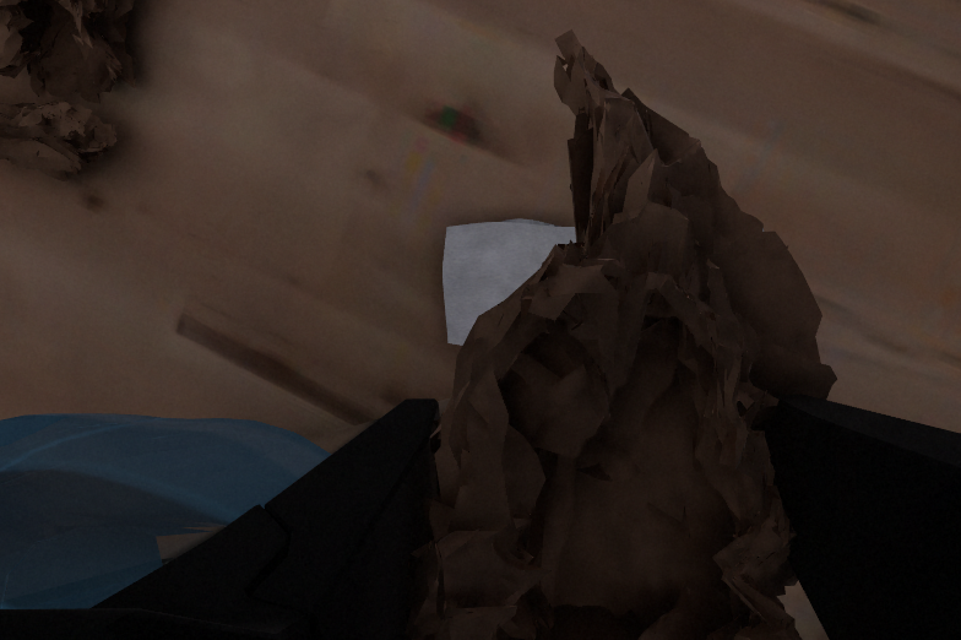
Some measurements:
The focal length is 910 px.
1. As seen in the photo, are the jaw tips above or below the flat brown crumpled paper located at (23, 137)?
below
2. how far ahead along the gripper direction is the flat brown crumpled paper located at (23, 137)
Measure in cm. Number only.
28.6
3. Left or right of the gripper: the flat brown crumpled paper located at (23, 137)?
left
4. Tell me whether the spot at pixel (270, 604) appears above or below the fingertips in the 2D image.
below
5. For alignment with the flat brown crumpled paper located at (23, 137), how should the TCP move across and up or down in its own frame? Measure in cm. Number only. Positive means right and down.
(-22.0, 1.7)
